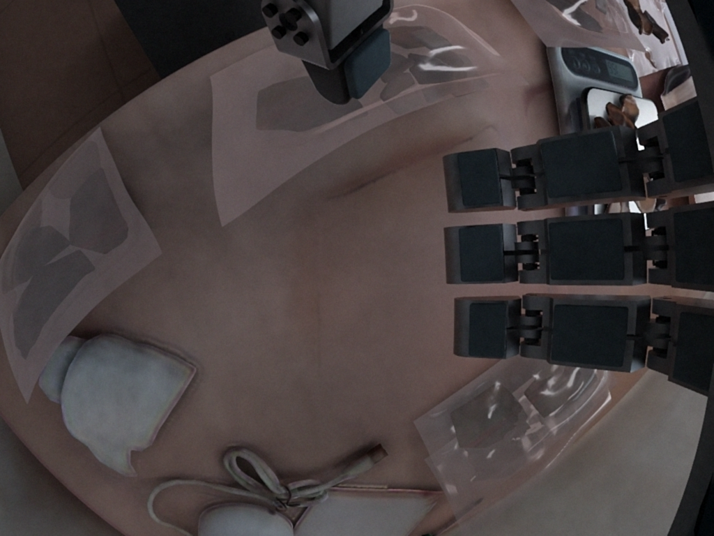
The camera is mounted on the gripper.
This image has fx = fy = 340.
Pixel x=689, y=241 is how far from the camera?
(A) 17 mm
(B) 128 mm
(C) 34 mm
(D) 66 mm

(D) 66 mm

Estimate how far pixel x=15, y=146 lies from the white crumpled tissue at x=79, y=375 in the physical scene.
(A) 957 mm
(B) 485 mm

(A) 957 mm

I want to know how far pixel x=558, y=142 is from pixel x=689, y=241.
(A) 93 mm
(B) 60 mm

(B) 60 mm

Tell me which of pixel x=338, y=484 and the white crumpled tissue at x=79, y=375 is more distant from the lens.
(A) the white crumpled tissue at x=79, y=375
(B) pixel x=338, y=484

(B) pixel x=338, y=484

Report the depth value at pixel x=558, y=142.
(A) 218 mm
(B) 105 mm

(B) 105 mm

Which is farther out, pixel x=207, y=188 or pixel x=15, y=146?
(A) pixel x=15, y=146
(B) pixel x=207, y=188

(A) pixel x=15, y=146

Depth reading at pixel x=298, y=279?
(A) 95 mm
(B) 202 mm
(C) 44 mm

(B) 202 mm

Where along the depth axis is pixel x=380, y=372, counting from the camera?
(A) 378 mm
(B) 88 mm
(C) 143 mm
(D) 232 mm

(D) 232 mm

